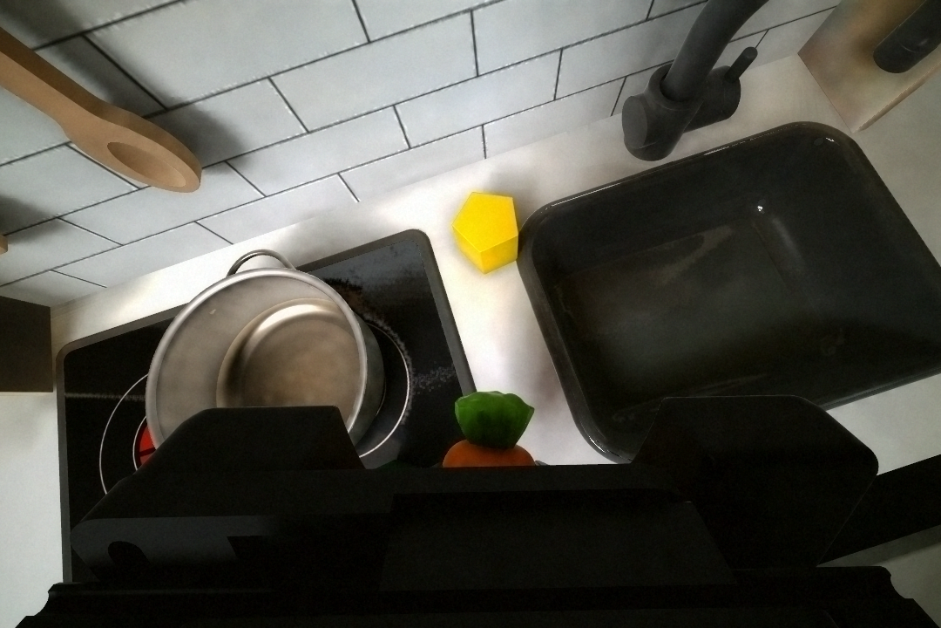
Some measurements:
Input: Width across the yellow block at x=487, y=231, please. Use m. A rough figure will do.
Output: Best guess: 0.04 m.
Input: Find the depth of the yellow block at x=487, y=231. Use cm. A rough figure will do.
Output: About 23 cm from the camera.
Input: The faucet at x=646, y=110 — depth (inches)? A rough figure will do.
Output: About 9 in from the camera.
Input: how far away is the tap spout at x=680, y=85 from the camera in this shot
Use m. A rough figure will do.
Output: I'd say 0.22 m.
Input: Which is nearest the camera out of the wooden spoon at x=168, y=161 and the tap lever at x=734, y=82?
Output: The wooden spoon is in front.
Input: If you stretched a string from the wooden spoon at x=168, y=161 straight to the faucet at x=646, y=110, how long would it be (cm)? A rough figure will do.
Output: roughly 26 cm
